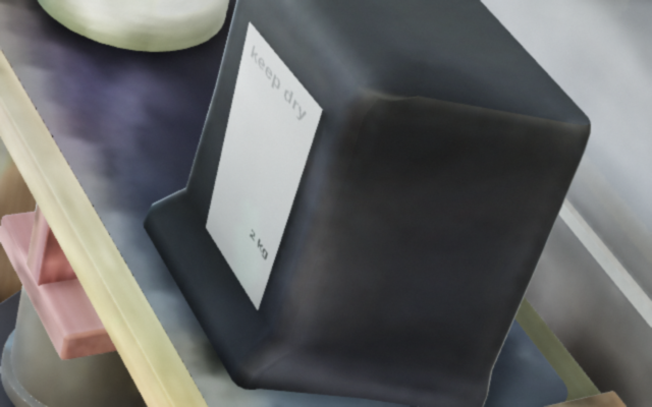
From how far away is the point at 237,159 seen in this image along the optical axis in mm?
401

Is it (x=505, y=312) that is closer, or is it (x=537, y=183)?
(x=537, y=183)

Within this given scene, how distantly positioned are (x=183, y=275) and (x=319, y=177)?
0.207ft

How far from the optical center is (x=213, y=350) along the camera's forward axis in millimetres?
404

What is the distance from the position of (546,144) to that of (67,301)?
165 mm

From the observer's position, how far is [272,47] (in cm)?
38.2

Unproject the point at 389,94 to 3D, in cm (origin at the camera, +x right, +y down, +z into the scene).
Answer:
(1.4, -2.3, 35.2)

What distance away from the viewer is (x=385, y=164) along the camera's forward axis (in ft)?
1.186

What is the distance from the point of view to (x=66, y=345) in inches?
17.94

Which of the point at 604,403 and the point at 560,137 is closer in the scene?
the point at 560,137

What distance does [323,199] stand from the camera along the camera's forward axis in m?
0.370

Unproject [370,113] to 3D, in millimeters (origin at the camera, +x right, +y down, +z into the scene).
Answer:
(10, -19, 353)

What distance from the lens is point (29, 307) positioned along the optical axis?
55.7 cm

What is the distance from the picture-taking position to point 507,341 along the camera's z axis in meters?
0.434

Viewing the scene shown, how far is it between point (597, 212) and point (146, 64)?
14.1cm

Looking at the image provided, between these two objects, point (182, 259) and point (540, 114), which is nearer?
point (540, 114)
